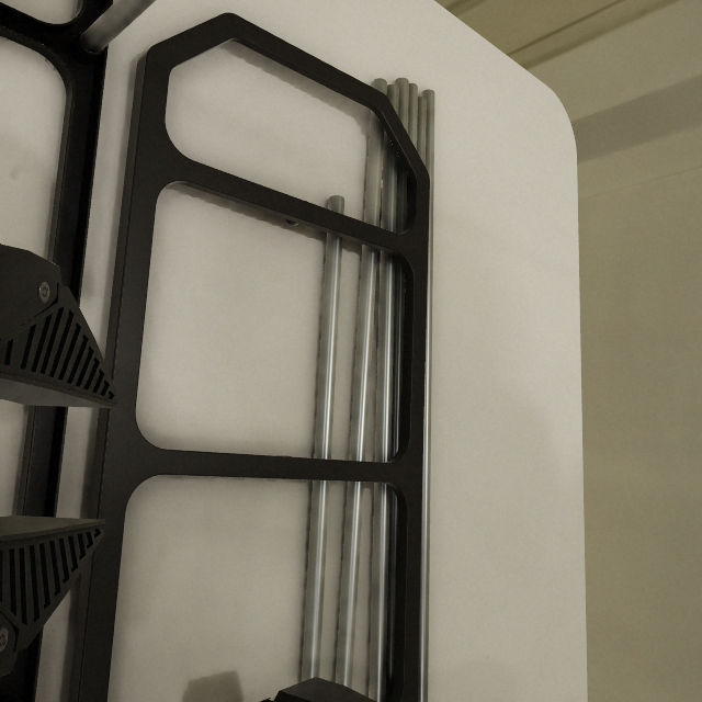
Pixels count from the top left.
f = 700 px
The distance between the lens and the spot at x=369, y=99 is 0.398 m.
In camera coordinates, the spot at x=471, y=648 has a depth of 0.444 m.
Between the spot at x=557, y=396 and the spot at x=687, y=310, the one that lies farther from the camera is the spot at x=687, y=310.
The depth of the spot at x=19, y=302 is 0.150 m.
